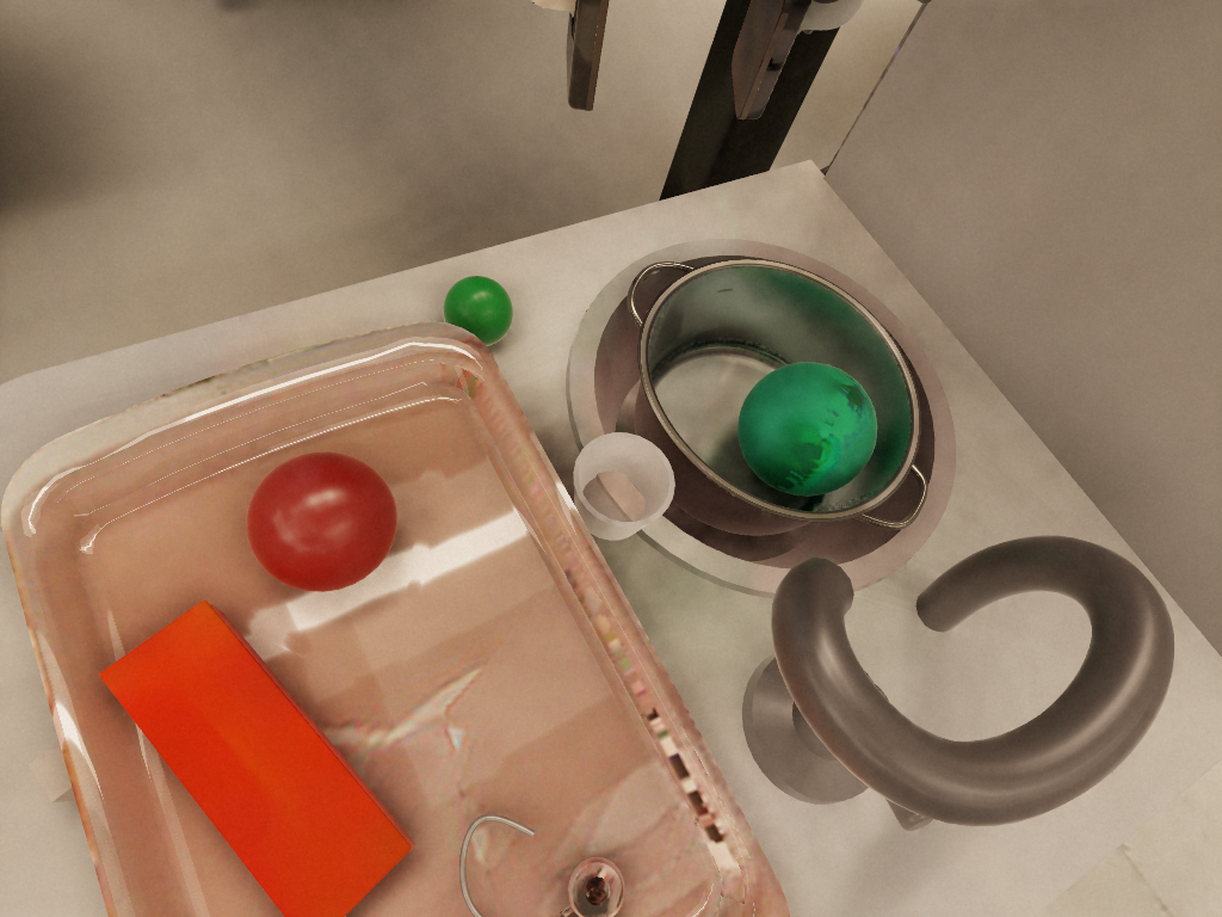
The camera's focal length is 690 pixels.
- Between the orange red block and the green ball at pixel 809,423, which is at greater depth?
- The green ball.
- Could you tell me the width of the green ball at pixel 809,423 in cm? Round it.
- 6 cm.
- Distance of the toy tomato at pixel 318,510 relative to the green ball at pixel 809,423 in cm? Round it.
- 18 cm.
